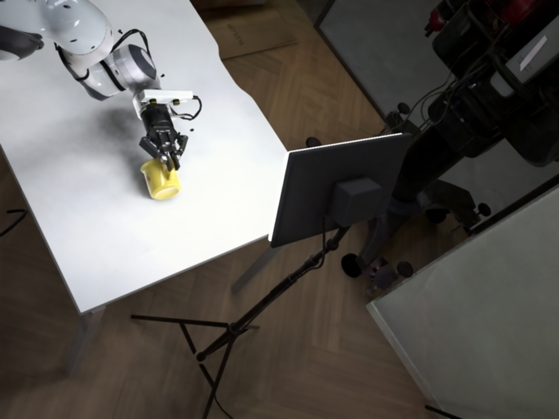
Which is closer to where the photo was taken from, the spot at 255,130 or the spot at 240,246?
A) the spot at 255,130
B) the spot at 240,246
B
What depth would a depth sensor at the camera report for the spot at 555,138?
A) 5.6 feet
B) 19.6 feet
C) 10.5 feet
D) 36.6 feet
A
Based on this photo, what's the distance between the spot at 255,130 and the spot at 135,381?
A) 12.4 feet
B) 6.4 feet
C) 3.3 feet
C
